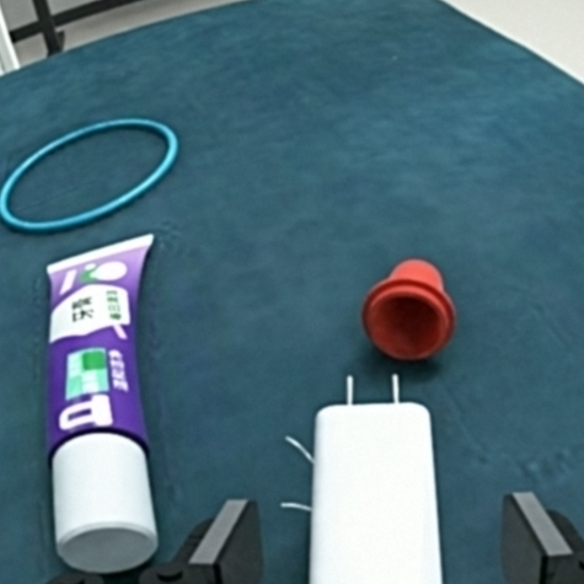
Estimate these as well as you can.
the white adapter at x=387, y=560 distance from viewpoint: 12.0 cm.
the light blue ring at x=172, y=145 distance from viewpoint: 36.0 cm.
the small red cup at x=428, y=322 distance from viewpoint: 22.8 cm.
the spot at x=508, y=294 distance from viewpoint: 24.0 cm.
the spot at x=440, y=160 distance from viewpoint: 31.9 cm.
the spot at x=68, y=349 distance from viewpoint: 21.4 cm.
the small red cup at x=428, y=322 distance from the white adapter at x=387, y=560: 12.1 cm.
